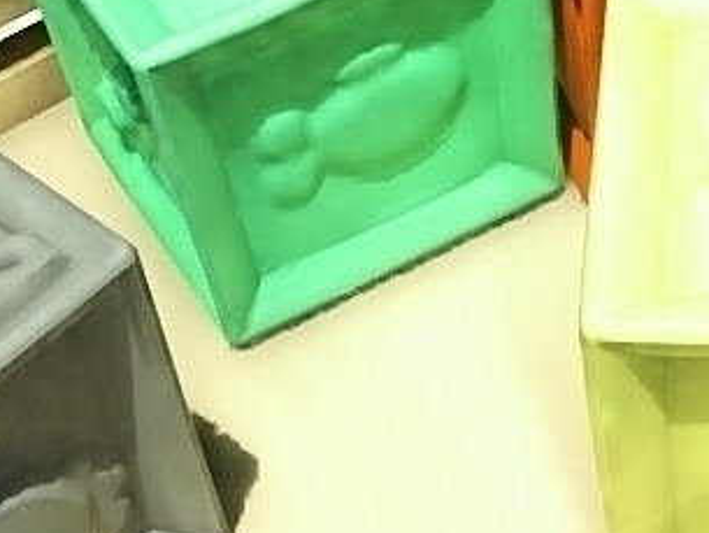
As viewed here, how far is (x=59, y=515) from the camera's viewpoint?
18.0 cm

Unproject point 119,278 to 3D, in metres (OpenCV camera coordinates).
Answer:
(-0.023, 0.001, 0.168)

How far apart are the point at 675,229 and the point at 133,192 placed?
103 millimetres

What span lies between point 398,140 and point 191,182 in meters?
0.029

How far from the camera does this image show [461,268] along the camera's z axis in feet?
0.754

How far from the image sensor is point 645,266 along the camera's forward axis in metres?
0.159

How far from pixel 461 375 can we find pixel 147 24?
0.061 meters

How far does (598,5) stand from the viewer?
200 mm

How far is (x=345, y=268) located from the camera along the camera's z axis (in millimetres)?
227

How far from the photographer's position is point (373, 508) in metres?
0.206

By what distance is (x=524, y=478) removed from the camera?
0.205 meters

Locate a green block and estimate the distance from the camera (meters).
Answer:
[284, 15], 0.192 meters

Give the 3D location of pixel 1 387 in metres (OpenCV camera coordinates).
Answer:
(-0.035, 0.012, 0.167)

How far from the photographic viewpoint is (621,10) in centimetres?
18.2
